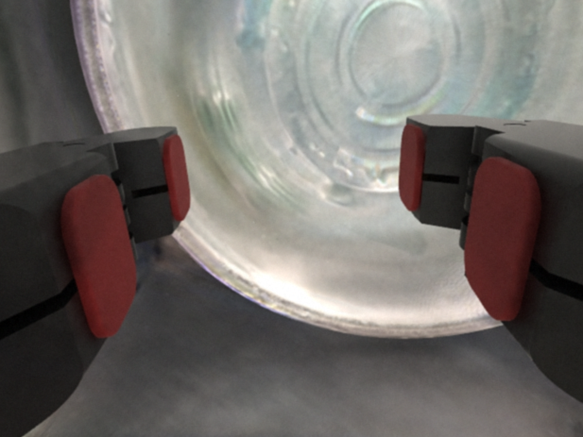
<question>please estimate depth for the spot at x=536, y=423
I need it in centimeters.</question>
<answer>25.1 cm</answer>
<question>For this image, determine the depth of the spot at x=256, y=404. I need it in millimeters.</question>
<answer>258 mm</answer>
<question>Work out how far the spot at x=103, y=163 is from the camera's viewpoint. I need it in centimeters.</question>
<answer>8.6 cm</answer>
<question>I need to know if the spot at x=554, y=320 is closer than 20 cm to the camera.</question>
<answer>yep</answer>
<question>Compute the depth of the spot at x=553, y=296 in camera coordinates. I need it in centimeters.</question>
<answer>6.2 cm</answer>
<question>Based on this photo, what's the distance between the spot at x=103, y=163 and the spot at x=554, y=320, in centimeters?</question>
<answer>10.2 cm</answer>
